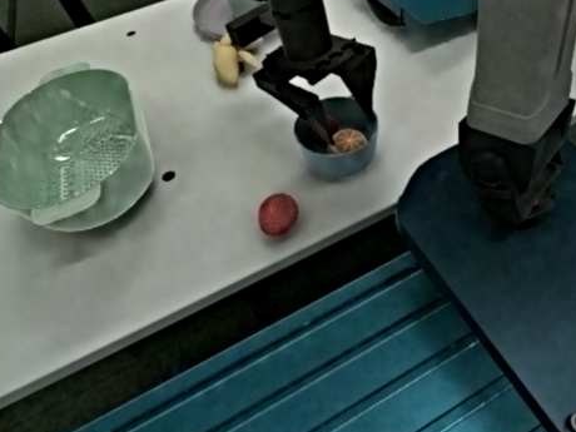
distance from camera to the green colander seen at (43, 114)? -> ~62.7 cm
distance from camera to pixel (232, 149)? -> ~59.5 cm
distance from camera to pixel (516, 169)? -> ~28.0 cm
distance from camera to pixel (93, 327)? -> ~48.3 cm
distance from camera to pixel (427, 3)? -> ~61.6 cm
